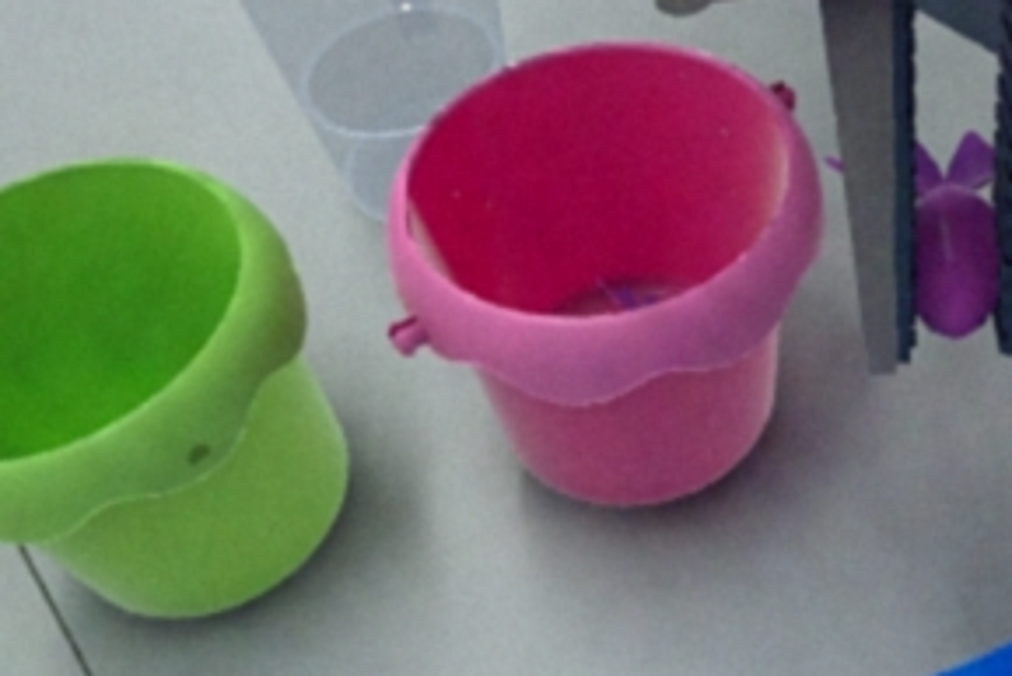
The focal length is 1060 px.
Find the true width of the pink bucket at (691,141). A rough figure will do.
Roughly 11 centimetres.
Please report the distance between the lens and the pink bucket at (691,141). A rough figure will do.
32 centimetres from the camera.
